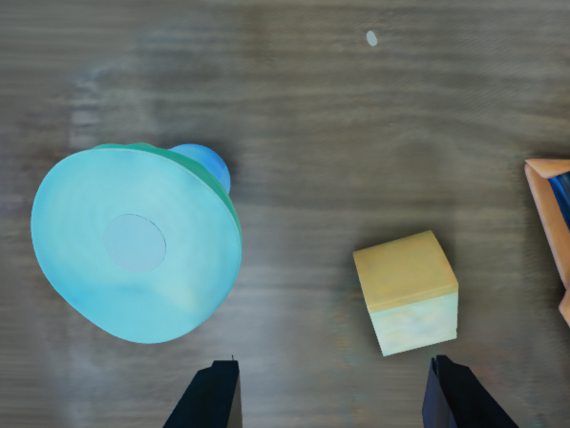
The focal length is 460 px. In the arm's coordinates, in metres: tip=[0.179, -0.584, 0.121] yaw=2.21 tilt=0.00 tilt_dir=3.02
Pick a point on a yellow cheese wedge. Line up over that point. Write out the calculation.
Yellow cheese wedge: at (422, 317)
Where the gripper would land: (323, 267)
Gap right in the image ≈ 0.042 m
Gap up in the image ≈ -0.014 m
Image right, in the arm's axes = (cos(yaw), sin(yaw)) = (cos(2.21), sin(2.21)) = (-0.597, 0.803)
Image up, in the arm's axes = (-sin(yaw), cos(yaw)) = (-0.803, -0.597)
Move = gap right · image right + gap up · image up = 0.042 · (-0.597, 0.803) + (-0.014) · (-0.803, -0.597) = (-0.014, 0.042) m
Target = tip + move = (0.179, -0.584) + (-0.014, 0.042) = (0.165, -0.542) m
Distance to move = √((-0.014)² + 0.042²) = 0.044 m
Lined up already (within 0.02 m)? 0.044 ≥ 0.02, so no
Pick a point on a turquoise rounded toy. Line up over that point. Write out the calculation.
Turquoise rounded toy: at (119, 265)
Where the gripper would land: (323, 267)
Gap right in the image ≈ -0.061 m
Gap up in the image ≈ 0.037 m
Image right, in the arm's axes = (cos(yaw), sin(yaw)) = (cos(2.21), sin(2.21)) = (-0.597, 0.803)
Image up, in the arm's axes = (-sin(yaw), cos(yaw)) = (-0.803, -0.597)
Move = gap right · image right + gap up · image up = -0.061 · (-0.597, 0.803) + 0.037 · (-0.803, -0.597) = (0.007, -0.071) m
Target = tip + move = (0.179, -0.584) + (0.007, -0.071) = (0.186, -0.655) m
Distance to move = √(0.007² + (-0.071)²) = 0.071 m
Lined up already (within 0.02 m)? 0.071 ≥ 0.02, so no
